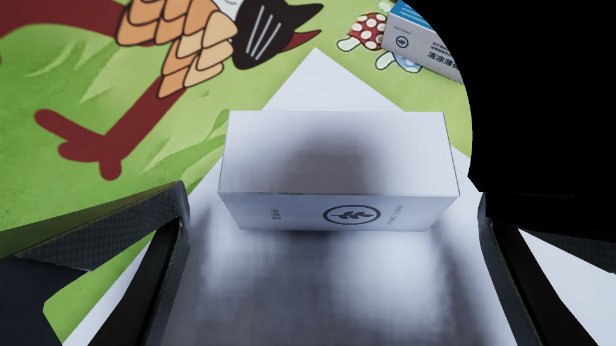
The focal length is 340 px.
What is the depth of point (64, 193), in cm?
16.6
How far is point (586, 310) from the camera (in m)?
0.134
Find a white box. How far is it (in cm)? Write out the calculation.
Position in the image: (403, 149)
Edge pixels: (220, 169), (455, 172)
Apparent size = √((455 − 220)² + (172 − 169)²) = 235 px
True size ≈ 8.1 cm
Distance from the camera = focal length × true size ÷ apparent size = 340 × 8.1 ÷ 235 = 11.7 cm
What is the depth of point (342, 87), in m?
0.187
